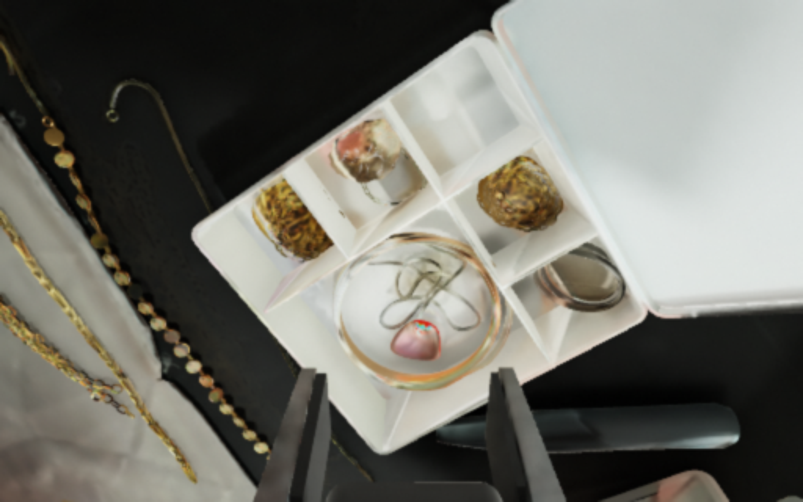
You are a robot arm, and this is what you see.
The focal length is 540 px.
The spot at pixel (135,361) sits 133 millimetres from the gripper's fingertips.
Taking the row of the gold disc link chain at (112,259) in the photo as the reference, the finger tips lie below it.
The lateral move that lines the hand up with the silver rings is 70 millimetres to the right.
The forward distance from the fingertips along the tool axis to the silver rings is 53 millimetres.
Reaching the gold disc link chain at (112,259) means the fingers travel 112 millimetres to the left, 13 millimetres up and 65 millimetres forward.
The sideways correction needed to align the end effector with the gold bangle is 11 millimetres to the right.
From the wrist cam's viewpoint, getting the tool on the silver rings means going up.
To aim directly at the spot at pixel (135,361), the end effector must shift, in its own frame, down.
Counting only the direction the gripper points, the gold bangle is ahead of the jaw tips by 51 millimetres.
